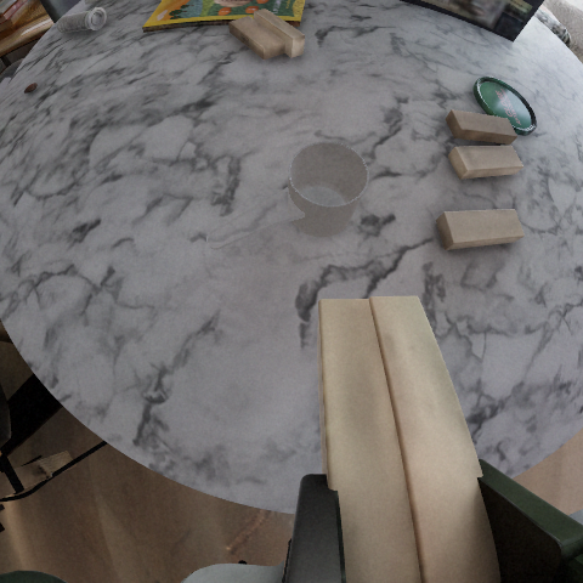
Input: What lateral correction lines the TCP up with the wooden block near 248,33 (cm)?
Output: About 9 centimeters left.
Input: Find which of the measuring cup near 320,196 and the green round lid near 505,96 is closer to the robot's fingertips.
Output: It would be the measuring cup.
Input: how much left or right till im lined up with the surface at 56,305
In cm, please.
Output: Looks like 21 centimeters left.
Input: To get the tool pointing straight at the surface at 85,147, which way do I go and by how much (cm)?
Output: It needs 22 centimeters left and 19 centimeters up.
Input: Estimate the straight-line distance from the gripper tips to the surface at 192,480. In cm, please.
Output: I estimate 17 centimeters.
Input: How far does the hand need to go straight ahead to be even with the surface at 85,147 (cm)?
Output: 12 centimeters from the fingertips.
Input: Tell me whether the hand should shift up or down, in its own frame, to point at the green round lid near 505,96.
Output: Go up.
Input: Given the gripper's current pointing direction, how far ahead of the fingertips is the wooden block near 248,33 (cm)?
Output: Approximately 14 centimeters.
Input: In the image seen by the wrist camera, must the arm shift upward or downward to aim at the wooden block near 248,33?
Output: Looks like up.
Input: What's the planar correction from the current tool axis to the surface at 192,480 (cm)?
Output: It's 10 centimeters left and 6 centimeters down in the gripper's frame.
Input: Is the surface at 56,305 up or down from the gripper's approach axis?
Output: You'd move up.
